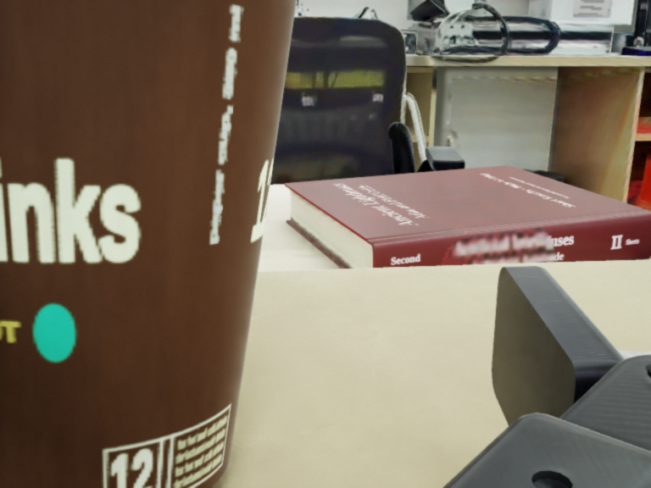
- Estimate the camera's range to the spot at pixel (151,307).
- 12.0 cm
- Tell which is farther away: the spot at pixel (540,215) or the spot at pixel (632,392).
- The spot at pixel (540,215)
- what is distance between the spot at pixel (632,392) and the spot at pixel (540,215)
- 49.9 cm
